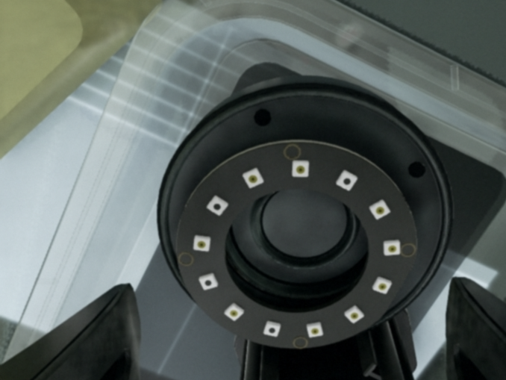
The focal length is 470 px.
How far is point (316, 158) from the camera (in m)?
0.105
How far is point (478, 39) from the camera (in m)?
0.126
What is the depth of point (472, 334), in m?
0.079
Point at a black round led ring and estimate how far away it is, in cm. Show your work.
Position in the image: (236, 180)
Opposite edges: (197, 186), (392, 300)
Apparent span = √((392 - 197)² + (300 - 186)²) = 226 px
Physical span ≈ 5.6 cm
Depth = focal length × physical span / apparent span = 470 × 5.6 / 226 = 11.6 cm
